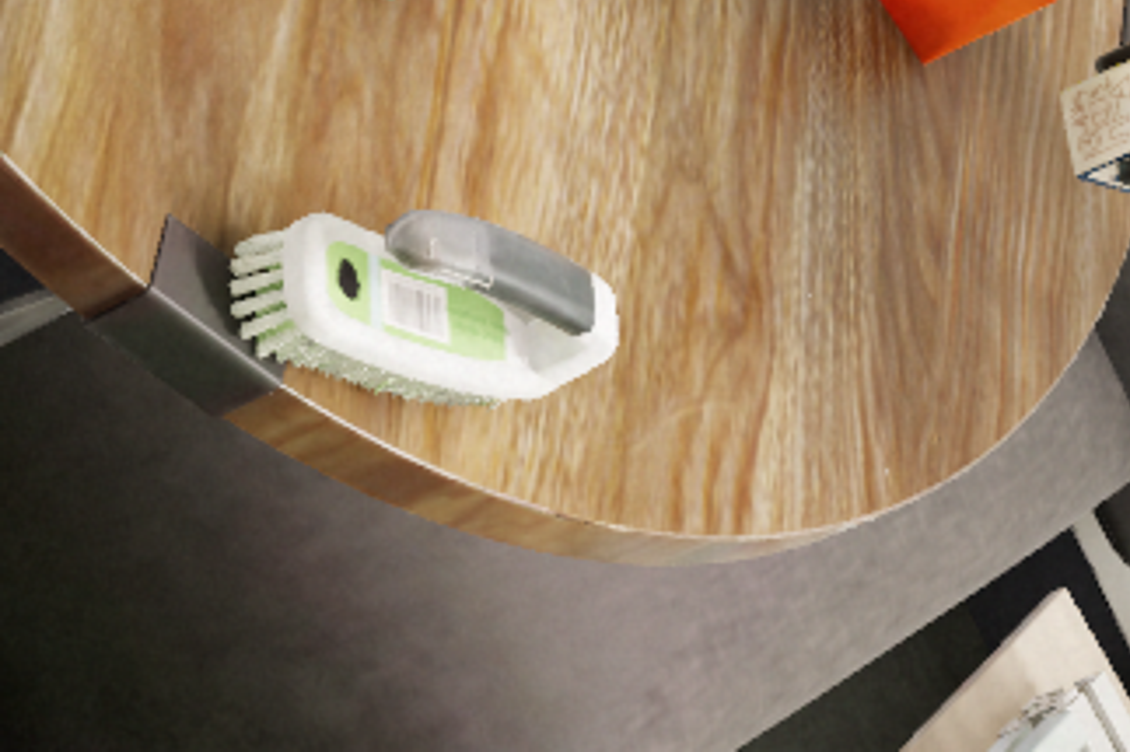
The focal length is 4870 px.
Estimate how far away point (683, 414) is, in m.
1.49
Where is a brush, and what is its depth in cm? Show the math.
Position in the image: (509, 327)
Endpoints: (230, 268), (614, 341)
Size in pixels = √((614 - 230)² + (341 - 268)²) = 391 px
Physical size ≈ 11.0 cm
Distance = focal length × physical size / size in pixels = 4870 × 11.0 / 391 = 137.0 cm
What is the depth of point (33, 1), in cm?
132.9
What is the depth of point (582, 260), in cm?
147.7
